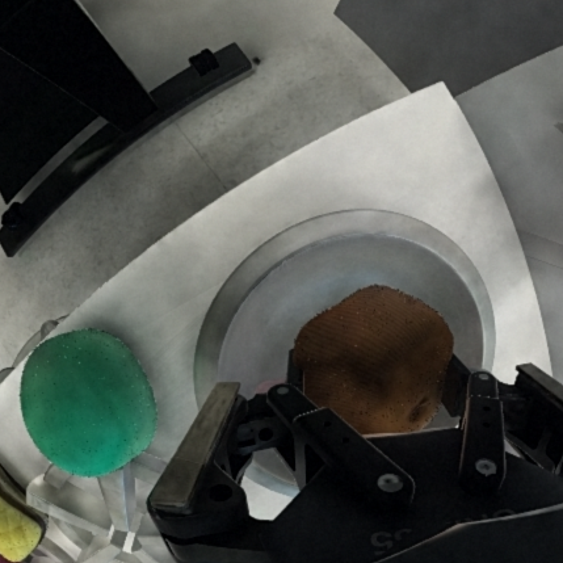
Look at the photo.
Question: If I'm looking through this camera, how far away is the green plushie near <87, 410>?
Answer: 10.7 centimeters.

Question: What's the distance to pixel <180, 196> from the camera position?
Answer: 57.2 centimeters.

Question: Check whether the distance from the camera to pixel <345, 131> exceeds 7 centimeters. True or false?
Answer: True.

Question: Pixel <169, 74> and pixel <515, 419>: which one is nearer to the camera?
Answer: Pixel <515, 419>.

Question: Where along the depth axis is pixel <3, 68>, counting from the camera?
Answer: 36.9 centimeters.

